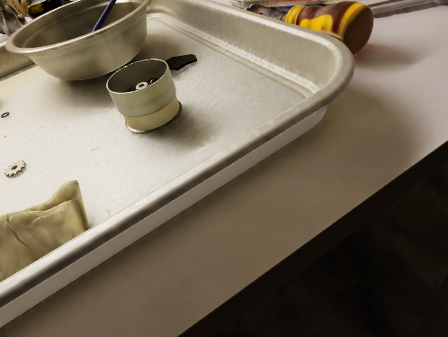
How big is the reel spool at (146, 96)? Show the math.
Actual size ~ 3.8 cm
Edges: (116, 107), (175, 87)
Apparent size = sqrt((175 - 116)**2 + (107 - 87)**2) = 62 px
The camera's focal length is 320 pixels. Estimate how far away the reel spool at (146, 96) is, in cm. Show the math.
Distance = focal length * actual size / apparent size = 320 * 3.8 / 62 = 19.6 cm
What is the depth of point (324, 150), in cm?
15.9
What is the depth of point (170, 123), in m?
0.199
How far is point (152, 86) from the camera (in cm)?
18.0
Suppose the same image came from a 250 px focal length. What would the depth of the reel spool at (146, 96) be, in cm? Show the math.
Distance = focal length * actual size / apparent size = 250 * 3.8 / 62 = 15.3 cm
